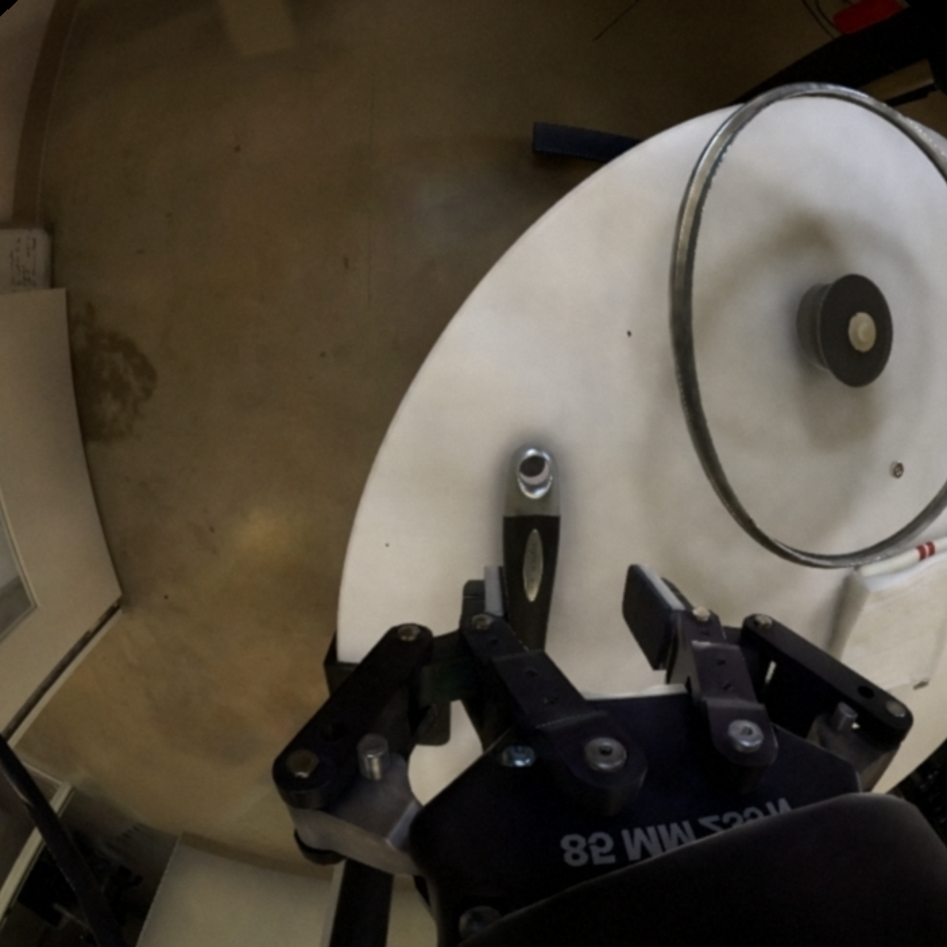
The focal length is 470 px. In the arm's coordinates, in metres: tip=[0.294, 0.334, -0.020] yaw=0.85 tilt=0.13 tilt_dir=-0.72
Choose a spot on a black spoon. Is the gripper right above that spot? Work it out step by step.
Black spoon: at (524, 567)
Going straight down, the gripper lands at: (541, 512)
Gap right in the image ≈ -0.007 m
Gap up in the image ≈ -0.027 m
Image right, in the arm's axes = (cos(yaw), sin(yaw)) = (cos(0.85), sin(0.85)) = (0.660, 0.751)
Image up, in the arm's axes = (-sin(yaw), cos(yaw)) = (-0.751, 0.660)
Move = gap right * image right + gap up * image up = -0.007 * (0.660, 0.751) + (-0.027) * (-0.751, 0.660) = (0.016, -0.023) m
Goal = tip + move = (0.294, 0.334) + (0.016, -0.023) = (0.310, 0.311) m
Distance to move = sqrt(0.016^2 + (-0.023)^2) = 0.028 m
Lined up (within 0.02 m)? 0.028 >= 0.02, so no
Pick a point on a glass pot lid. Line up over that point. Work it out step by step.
Glass pot lid: at (880, 341)
Going straight down, the gripper lands at: (541, 512)
Gap right in the image ≈ 0.180 m
Gap up in the image ≈ 0.106 m
Image right, in the arm's axes = (cos(yaw), sin(yaw)) = (cos(0.85), sin(0.85)) = (0.660, 0.751)
Image up, in the arm's axes = (-sin(yaw), cos(yaw)) = (-0.751, 0.660)
Move = gap right * image right + gap up * image up = 0.180 * (0.660, 0.751) + 0.106 * (-0.751, 0.660) = (0.039, 0.205) m
Goal = tip + move = (0.294, 0.334) + (0.039, 0.205) = (0.333, 0.539) m
Distance to move = sqrt(0.039^2 + 0.205^2) = 0.209 m
Lined up before the move (within 0.02 m)? 0.209 >= 0.02, so no
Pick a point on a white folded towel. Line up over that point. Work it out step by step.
White folded towel: at (912, 610)
Going straight down, the gripper lands at: (541, 512)
Gap right in the image ≈ 0.326 m
Gap up in the image ≈ -0.083 m
Image right, in the arm's axes = (cos(yaw), sin(yaw)) = (cos(0.85), sin(0.85)) = (0.660, 0.751)
Image up, in the arm's axes = (-sin(yaw), cos(yaw)) = (-0.751, 0.660)
Move = gap right * image right + gap up * image up = 0.326 * (0.660, 0.751) + (-0.083) * (-0.751, 0.660) = (0.277, 0.190) m
Goal = tip + move = (0.294, 0.334) + (0.277, 0.190) = (0.571, 0.524) m
Distance to move = sqrt(0.277^2 + 0.190^2) = 0.336 m
Lined up before the move (within 0.02 m)? 0.336 >= 0.02, so no
